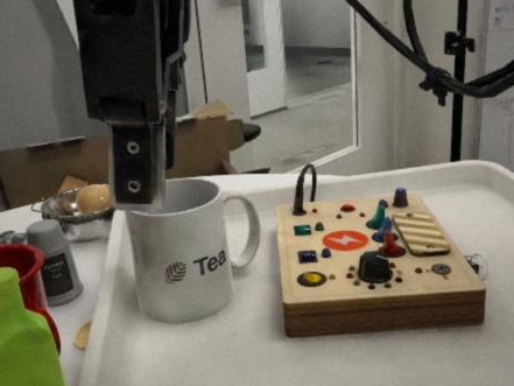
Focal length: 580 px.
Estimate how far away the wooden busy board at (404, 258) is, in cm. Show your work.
Physical size: about 16.9 cm
Endpoints: (279, 267), (479, 254)
Size in pixels = sqrt((479 - 279)^2 + (267 - 254)^2) = 200 px
Depth = focal length * physical size / size in pixels = 580 * 16.9 / 200 = 49.0 cm
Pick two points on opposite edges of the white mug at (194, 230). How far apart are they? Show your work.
Physical size: about 12.1 cm
Endpoints: (186, 178), (208, 316)
Size in pixels = sqrt((208 - 186)^2 + (316 - 178)^2) = 140 px
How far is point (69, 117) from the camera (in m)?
1.248
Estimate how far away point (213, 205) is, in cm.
45.1
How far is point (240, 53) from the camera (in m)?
1.735
